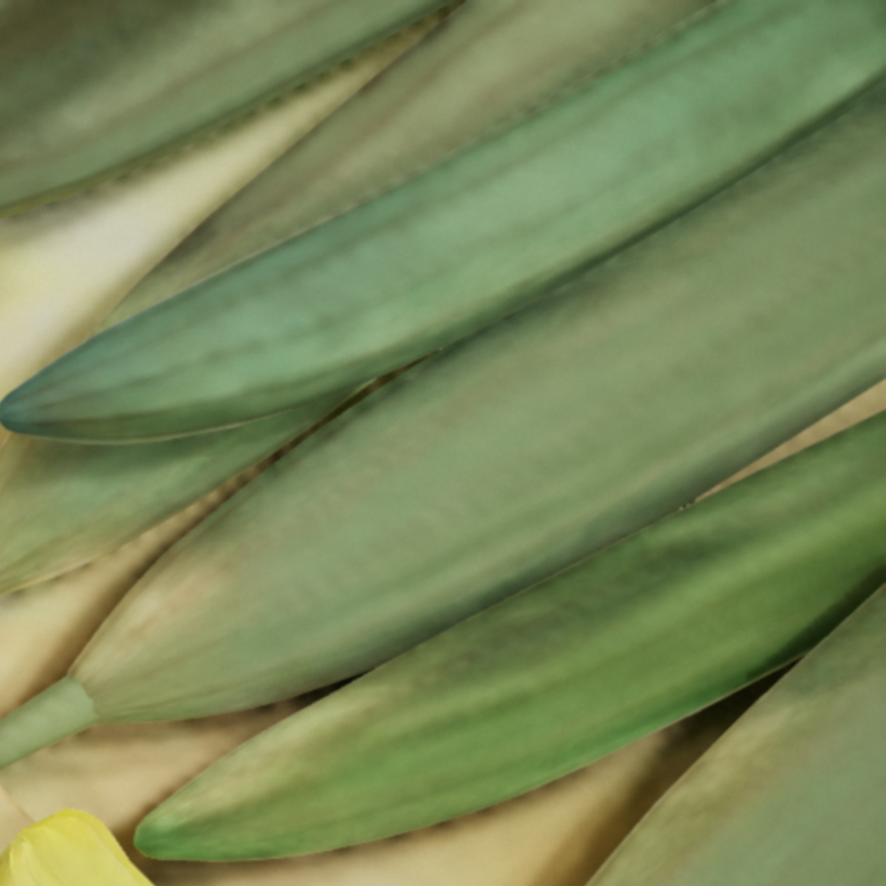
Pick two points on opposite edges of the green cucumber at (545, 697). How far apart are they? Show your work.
Physical size ≈ 3.2 cm
Endpoints: (497, 604), (582, 768)
Size in pixels = √((582 − 497)² + (768 − 604)²) = 185 px
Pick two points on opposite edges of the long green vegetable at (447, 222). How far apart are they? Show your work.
Physical size ≈ 3.1 cm
Endpoints: (418, 167), (500, 318)
Size in pixels = √((500 − 418)² + (318 − 167)²) = 172 px
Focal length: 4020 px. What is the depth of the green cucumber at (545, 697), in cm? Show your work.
Depth = focal length × physical size / size in pixels = 4020 × 3.2 / 185 = 69.5 cm
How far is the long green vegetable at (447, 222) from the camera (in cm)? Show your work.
Depth = focal length × physical size / size in pixels = 4020 × 3.1 / 172 = 72.5 cm
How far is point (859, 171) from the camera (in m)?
0.743
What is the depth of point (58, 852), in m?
0.583
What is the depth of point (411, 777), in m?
0.690
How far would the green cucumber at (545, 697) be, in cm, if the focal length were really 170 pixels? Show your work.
Depth = focal length × physical size / size in pixels = 170 × 3.2 / 185 = 2.9 cm
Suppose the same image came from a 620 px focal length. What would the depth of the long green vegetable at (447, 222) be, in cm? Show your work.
Depth = focal length × physical size / size in pixels = 620 × 3.1 / 172 = 11.2 cm
